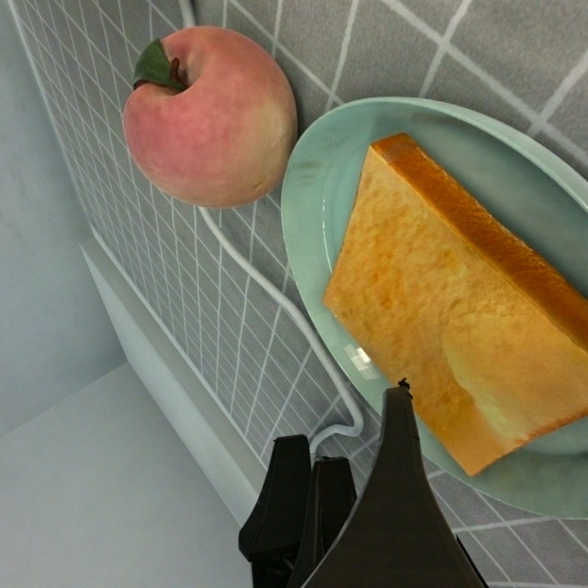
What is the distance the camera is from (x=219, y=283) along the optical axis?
1.532ft

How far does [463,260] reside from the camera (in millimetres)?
164

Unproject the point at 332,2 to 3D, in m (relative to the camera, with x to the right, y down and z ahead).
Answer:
(0.014, -0.107, 0.183)

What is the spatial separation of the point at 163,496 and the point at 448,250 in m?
1.27

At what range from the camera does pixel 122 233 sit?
0.71m

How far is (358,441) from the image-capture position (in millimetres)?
388

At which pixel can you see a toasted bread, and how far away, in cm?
(491, 344), 17.1 cm

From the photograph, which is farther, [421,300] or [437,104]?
[421,300]

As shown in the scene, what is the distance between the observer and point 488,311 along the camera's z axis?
16.5 centimetres

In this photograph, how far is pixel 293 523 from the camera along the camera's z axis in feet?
1.01

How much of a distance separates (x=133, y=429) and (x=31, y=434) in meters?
0.26

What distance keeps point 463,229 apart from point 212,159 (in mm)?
98

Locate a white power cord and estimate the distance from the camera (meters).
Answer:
(211,220), 0.342 meters

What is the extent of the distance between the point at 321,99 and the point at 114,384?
4.346 ft

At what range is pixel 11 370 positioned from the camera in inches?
43.32

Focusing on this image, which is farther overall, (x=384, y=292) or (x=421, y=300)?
(x=384, y=292)

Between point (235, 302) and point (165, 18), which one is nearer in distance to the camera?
point (165, 18)

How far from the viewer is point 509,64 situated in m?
0.14

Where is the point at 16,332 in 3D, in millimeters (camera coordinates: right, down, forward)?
(-566, 78, 1015)

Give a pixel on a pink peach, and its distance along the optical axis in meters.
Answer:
[190, 136], 0.189 meters
